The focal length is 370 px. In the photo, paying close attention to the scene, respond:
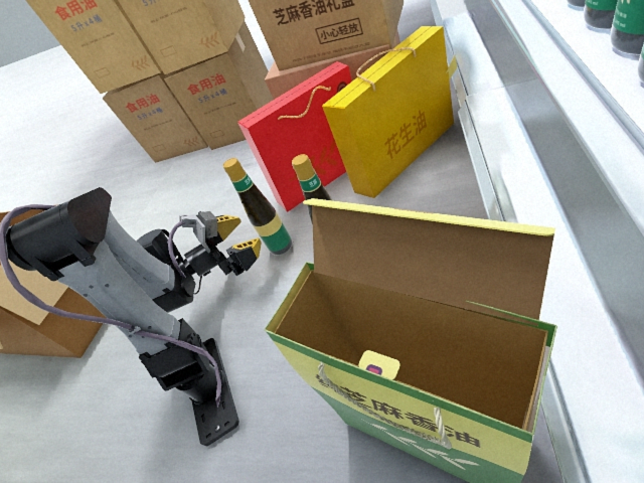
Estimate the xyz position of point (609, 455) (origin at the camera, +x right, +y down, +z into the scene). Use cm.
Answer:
(29.4, 21.8, 36.6)

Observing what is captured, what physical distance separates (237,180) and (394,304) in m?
0.472

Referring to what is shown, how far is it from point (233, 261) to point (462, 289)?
0.529 meters

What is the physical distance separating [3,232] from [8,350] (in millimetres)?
694

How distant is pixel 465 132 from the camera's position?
82.7 cm

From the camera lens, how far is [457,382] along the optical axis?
0.480m

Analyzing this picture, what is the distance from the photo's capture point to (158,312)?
607 mm

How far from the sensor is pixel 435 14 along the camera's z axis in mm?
1359

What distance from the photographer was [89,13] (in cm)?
108.8

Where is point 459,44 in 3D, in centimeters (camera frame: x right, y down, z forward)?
(40.6, -57.9, 107.7)

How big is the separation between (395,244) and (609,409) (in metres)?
0.301

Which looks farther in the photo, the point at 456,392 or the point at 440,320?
the point at 456,392

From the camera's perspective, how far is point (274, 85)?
0.994m

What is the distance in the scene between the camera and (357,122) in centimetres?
79.8

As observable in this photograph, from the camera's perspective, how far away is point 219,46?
3.758 ft

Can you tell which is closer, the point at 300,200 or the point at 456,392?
the point at 456,392

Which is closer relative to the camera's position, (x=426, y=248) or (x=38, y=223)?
(x=426, y=248)

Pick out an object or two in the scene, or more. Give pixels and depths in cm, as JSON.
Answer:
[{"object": "dark glass bottle", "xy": [256, 209], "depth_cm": 80.0}, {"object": "bright yellow gift box", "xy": [365, 134], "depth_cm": 82.6}, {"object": "yellow green container", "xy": [363, 405], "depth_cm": 40.3}]
